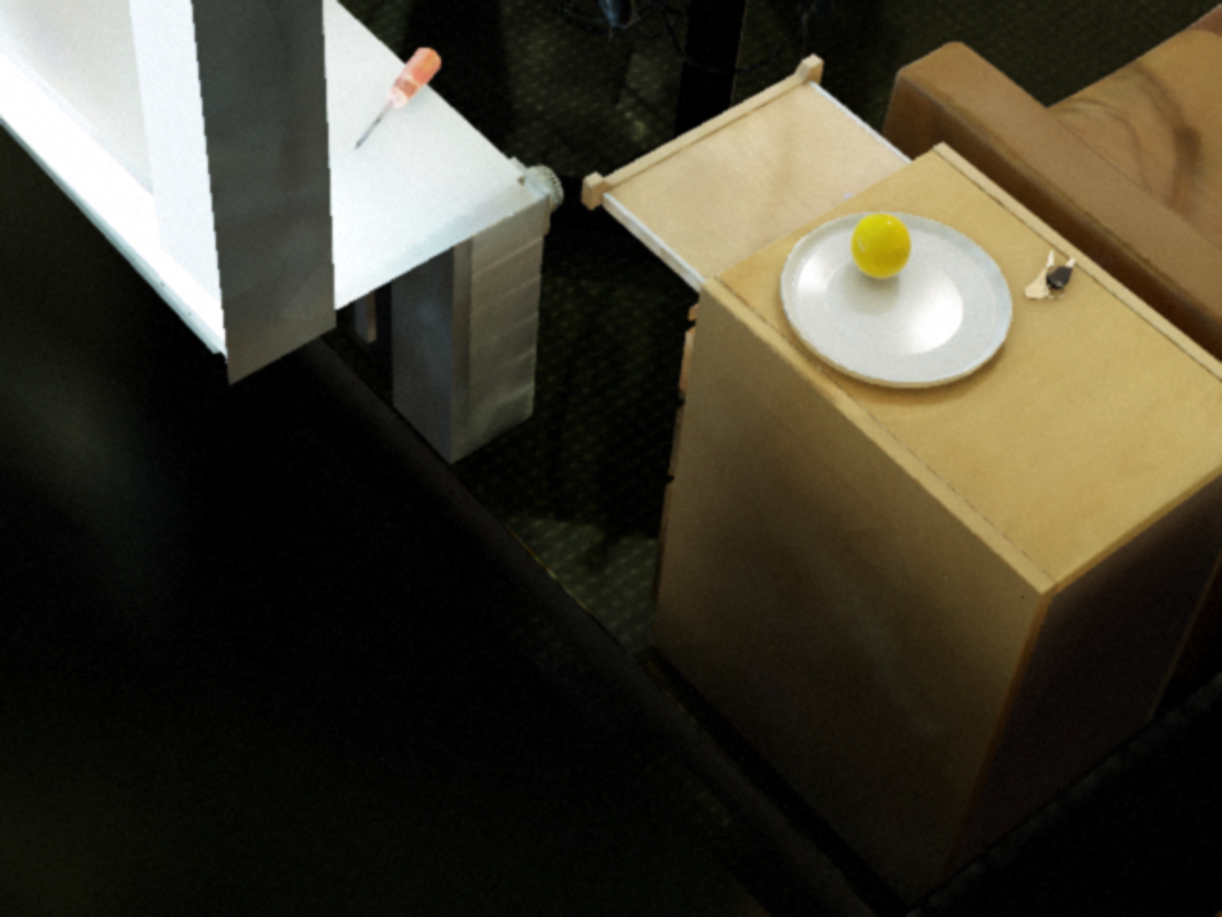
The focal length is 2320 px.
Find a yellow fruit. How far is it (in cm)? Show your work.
Location: (890, 235)
Edges: (880, 213), (880, 278)
Size in pixels = 278 - 213 = 65 px
True size ≈ 7.4 cm
Depth = focal length * true size / size in pixels = 2320 * 7.4 / 65 = 264.1 cm
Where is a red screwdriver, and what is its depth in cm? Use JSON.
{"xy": [419, 63], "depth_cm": 277.7}
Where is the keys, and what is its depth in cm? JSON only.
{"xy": [1033, 291], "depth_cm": 271.3}
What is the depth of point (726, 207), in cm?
282.4
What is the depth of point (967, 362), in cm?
263.0
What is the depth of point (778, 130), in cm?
291.4
